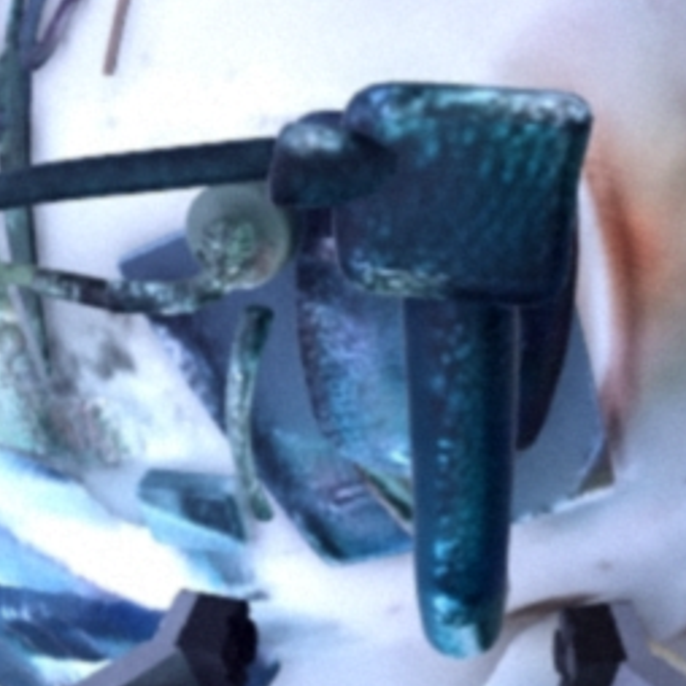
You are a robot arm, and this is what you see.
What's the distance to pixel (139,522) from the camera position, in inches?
13.6 in.
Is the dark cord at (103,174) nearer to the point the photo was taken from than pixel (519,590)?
Yes.
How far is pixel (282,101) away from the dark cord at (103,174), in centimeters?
14.5 cm.
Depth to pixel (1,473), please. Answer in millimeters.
333 mm.
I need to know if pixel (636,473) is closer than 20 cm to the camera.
No.
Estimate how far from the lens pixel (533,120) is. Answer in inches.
3.8 in.
